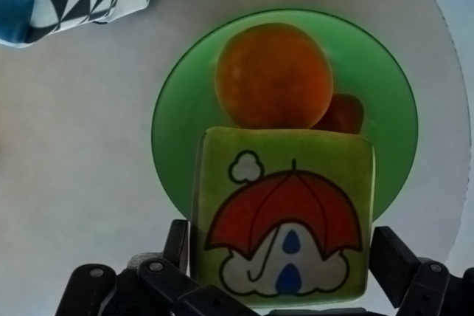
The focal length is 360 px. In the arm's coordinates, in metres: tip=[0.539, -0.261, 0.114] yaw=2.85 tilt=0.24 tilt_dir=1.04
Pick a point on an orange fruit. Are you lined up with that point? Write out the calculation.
Orange fruit: pixel (291, 95)
Spot straight below the gripper: (273, 166)
Gap right in the image ≈ 0.002 m
Gap up in the image ≈ 0.055 m
Image right, in the arm's axes = (cos(yaw), sin(yaw)) = (cos(2.85), sin(2.85)) = (-0.958, 0.287)
Image up, in the arm's axes = (-sin(yaw), cos(yaw)) = (-0.287, -0.958)
Move = gap right × image right + gap up × image up = 0.002 × (-0.958, 0.287) + 0.055 × (-0.287, -0.958) = (-0.018, -0.052) m
New position = tip + move = (0.539, -0.261) + (-0.018, -0.052) = (0.521, -0.313) m
Length of the move = √((-0.018)² + (-0.052)²) = 0.055 m
Lined up (within 0.02 m)? 0.055 ≥ 0.02, so no
